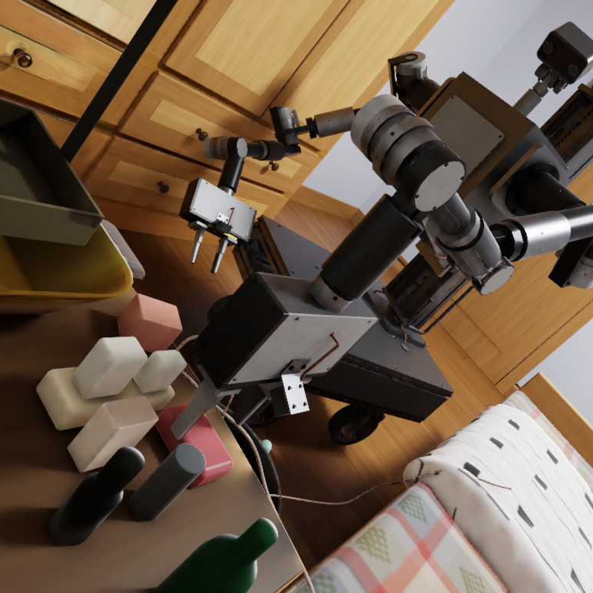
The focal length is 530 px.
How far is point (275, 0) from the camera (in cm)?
134.3
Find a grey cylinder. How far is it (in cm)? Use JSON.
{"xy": [178, 473], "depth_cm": 40.0}
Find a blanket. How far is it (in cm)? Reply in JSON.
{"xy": [501, 523], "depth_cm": 88.1}
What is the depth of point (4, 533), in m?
0.34
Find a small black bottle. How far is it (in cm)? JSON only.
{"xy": [81, 515], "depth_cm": 35.4}
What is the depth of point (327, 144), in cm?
196.7
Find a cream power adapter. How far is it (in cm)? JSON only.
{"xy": [70, 391], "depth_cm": 42.7}
